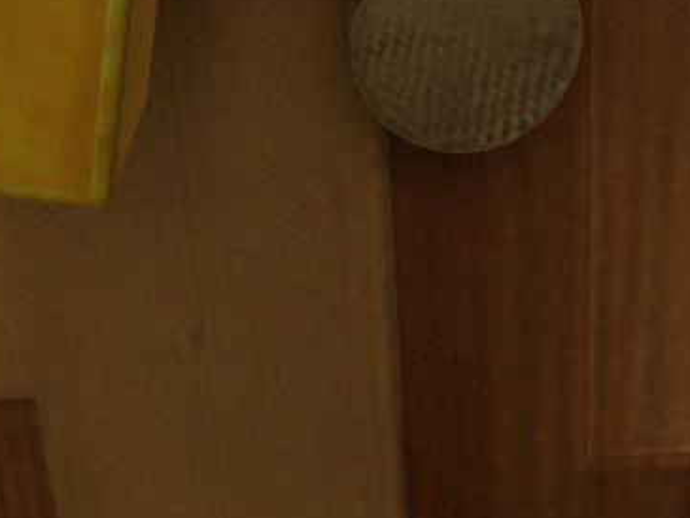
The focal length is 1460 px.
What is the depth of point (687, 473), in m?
0.24
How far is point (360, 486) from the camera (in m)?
0.24
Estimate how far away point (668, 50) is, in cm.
20.7
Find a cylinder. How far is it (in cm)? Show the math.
Location: (430, 53)
Edge pixels: (348, 28), (580, 8)
Apparent size = √((580 - 348)² + (28 - 8)²) = 233 px
Actual size ≈ 2.8 cm
Distance = focal length × actual size / apparent size = 1460 × 2.8 / 233 = 17.5 cm
